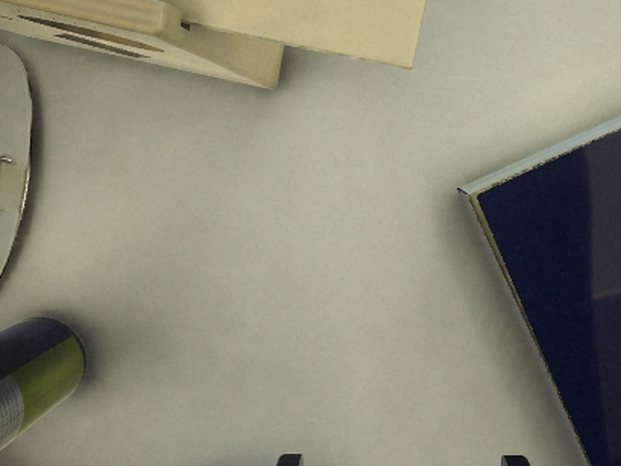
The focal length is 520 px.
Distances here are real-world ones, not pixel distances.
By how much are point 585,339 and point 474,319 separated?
66 millimetres

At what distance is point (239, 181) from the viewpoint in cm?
29.4

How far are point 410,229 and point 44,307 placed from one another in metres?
0.212

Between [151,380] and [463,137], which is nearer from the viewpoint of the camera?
[463,137]

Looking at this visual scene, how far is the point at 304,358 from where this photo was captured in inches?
12.04

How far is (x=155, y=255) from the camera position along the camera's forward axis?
30.9cm

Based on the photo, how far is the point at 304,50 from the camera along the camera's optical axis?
0.908 feet

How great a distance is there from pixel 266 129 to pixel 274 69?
0.034 metres

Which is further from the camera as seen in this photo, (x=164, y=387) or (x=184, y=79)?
(x=164, y=387)

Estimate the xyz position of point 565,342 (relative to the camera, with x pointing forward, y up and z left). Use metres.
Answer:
(0.233, -0.051, -0.120)

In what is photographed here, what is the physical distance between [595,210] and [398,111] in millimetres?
112

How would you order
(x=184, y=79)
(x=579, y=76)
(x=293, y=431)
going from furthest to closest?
(x=293, y=431) → (x=184, y=79) → (x=579, y=76)

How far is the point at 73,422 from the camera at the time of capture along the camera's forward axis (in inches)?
13.13

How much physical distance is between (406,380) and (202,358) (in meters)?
0.117

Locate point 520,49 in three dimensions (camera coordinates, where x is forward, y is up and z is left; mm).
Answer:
(259, 98, -111)

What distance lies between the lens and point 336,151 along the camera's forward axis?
0.283 m

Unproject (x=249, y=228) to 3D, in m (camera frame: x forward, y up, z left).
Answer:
(0.298, 0.003, 0.032)

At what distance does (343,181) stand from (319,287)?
0.202 feet

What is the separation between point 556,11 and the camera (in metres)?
0.253

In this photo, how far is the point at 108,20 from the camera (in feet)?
0.477

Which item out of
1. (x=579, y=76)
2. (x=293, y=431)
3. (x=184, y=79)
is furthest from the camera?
(x=293, y=431)

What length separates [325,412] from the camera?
30.9 centimetres
